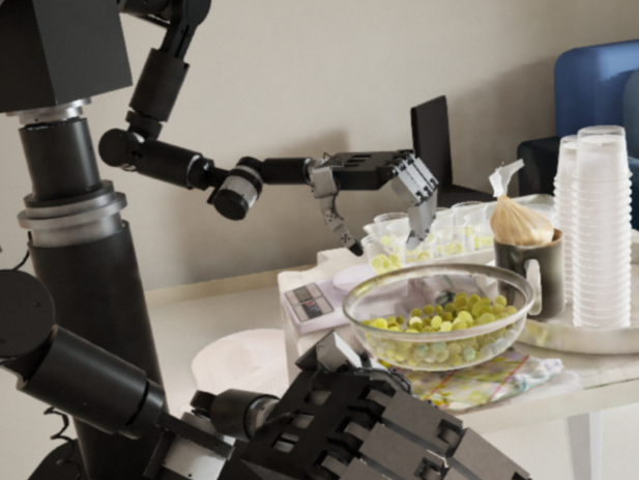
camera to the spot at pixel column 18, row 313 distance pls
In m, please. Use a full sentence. From the lens, the spot at pixel column 18, row 313 is about 0.586 m away.
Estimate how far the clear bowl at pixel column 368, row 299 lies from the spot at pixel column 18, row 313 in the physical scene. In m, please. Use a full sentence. distance from the spot at pixel column 18, row 313 to the clear bowl at pixel column 368, row 299 is roughly 0.580 m
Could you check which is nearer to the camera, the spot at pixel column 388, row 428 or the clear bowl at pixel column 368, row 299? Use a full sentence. Checking the spot at pixel column 388, row 428 against the clear bowl at pixel column 368, row 299, the one with less depth is the spot at pixel column 388, row 428.
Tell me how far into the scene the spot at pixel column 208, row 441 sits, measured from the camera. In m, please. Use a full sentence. The distance between the lens and the spot at pixel column 208, row 441 is 0.761 m.
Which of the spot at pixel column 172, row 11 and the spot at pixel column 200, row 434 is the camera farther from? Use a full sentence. Checking the spot at pixel column 172, row 11 against the spot at pixel column 200, row 434, the farther from the camera turns out to be the spot at pixel column 172, row 11.
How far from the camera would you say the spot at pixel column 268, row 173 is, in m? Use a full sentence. The spot at pixel column 268, row 173 is at a depth of 1.275 m.
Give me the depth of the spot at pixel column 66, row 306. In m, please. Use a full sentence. The distance between the camera and the spot at pixel column 66, row 306 comes out to 1.071 m.
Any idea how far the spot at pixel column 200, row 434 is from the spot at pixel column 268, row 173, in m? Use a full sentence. The spot at pixel column 268, row 173 lies at a distance from the spot at pixel column 200, row 434 of about 0.611 m.
